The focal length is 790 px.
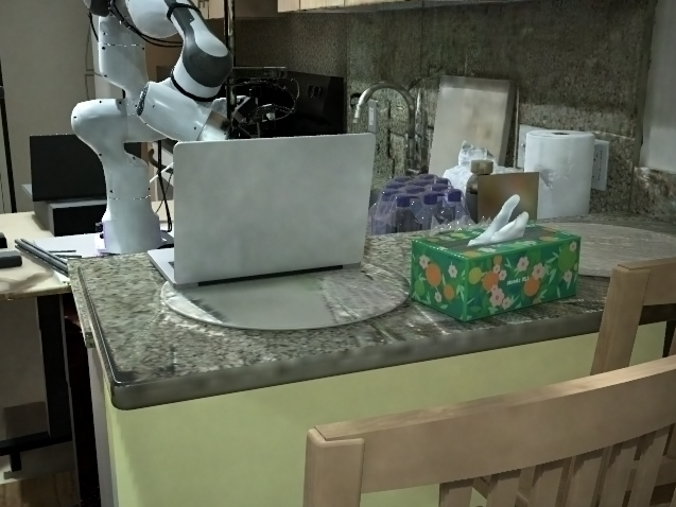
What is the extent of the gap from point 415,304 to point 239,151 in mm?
337

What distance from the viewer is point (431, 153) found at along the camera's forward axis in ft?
8.098

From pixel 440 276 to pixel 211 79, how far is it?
2.210ft

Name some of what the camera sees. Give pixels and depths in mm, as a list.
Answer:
- round placemat (288, 296): 1162 mm
- white tissue (503, 231): 1145 mm
- wooden chair (398, 441): 605 mm
- green tissue box (491, 281): 1079 mm
- silver laptop (217, 192): 1141 mm

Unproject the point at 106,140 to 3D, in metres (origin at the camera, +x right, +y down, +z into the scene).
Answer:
(-0.570, -0.279, 1.941)

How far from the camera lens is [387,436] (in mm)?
601

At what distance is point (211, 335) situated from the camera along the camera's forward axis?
1026mm

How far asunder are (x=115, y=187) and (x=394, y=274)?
99.4cm

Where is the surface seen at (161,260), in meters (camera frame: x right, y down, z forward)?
(-0.293, 0.011, 1.310)

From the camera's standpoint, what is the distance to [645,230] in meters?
1.560

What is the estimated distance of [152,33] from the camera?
65.61 inches

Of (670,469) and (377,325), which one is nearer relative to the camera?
(377,325)

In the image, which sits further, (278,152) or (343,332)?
(278,152)

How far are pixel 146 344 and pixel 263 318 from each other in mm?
161

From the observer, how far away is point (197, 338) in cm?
101.5

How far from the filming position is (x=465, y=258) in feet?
3.439

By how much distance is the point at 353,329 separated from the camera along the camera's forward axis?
3.442ft

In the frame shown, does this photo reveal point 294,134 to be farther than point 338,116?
Yes
